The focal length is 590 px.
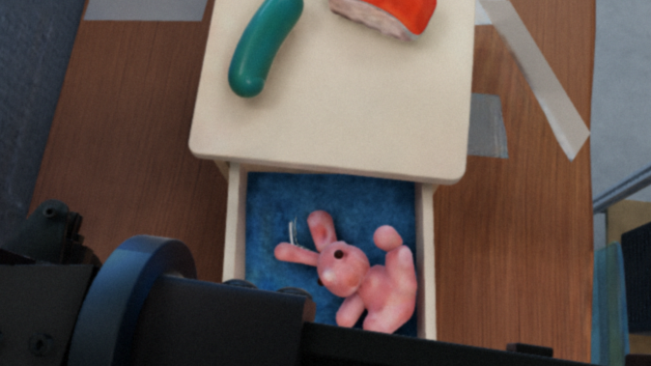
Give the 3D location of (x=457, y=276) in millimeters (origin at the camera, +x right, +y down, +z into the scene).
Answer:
(90, 64, 401)

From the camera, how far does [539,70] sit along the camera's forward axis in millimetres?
443

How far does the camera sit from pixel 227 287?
13.1 centimetres

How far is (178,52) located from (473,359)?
38.3 centimetres

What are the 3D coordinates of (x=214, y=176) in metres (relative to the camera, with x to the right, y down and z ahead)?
(-0.079, -0.005, 0.425)

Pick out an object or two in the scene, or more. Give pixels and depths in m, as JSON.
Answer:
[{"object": "green cucumber toy", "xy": [268, 42], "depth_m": 0.317}, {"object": "pink plush toy", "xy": [393, 295], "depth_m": 0.313}]

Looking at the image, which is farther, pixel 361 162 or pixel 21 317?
pixel 361 162

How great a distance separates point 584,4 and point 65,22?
1.310 feet

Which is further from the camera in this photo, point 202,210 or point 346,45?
point 202,210

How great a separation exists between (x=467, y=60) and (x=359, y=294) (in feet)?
0.474

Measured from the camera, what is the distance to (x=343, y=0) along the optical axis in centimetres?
32.4

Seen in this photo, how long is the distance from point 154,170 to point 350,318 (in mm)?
192

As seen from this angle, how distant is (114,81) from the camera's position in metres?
0.447

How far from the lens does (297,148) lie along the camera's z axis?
0.321 metres

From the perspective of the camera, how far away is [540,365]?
0.124 m

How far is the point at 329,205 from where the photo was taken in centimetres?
36.0

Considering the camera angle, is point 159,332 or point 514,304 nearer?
point 159,332

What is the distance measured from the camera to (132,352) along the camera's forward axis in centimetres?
12.6
